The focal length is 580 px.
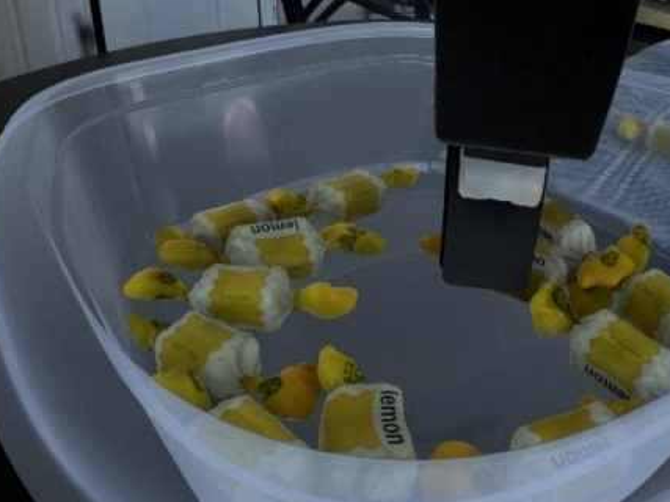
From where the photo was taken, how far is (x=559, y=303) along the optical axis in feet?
0.403

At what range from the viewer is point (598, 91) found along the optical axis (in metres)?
0.074

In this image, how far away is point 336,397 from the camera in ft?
0.328

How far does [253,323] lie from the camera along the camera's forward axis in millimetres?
131

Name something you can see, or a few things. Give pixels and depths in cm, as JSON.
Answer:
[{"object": "sweet", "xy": [289, 237], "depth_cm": 14.9}]

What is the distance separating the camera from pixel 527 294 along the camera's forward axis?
13.9 centimetres

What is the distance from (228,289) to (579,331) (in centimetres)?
7.8

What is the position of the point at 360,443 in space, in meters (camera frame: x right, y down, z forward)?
(0.004, 0.032, 0.091)

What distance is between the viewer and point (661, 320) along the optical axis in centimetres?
11.9

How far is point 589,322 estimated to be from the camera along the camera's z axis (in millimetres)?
117

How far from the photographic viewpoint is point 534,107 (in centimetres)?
8.0

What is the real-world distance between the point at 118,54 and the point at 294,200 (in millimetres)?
362

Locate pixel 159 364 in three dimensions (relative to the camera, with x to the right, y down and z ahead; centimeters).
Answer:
(-3.7, 2.4, 11.7)
